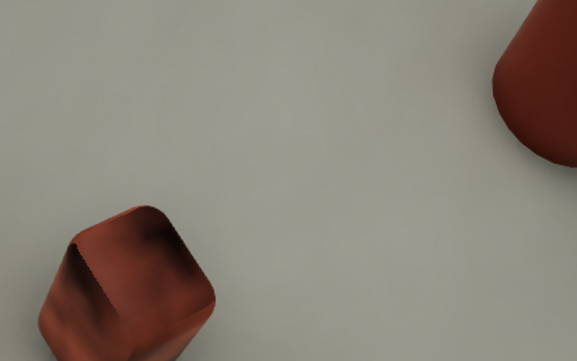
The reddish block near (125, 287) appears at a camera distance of 18.6 centimeters.
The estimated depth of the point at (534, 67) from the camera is 27.1 centimeters.
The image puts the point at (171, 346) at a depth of 19.4 centimeters.
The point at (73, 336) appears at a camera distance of 20.1 centimeters.
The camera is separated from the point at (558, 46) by 26.1 centimeters.
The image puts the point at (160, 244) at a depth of 19.2 centimeters.
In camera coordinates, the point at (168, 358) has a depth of 20.4 centimeters.
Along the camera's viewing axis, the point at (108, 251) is 18.8 centimeters out.
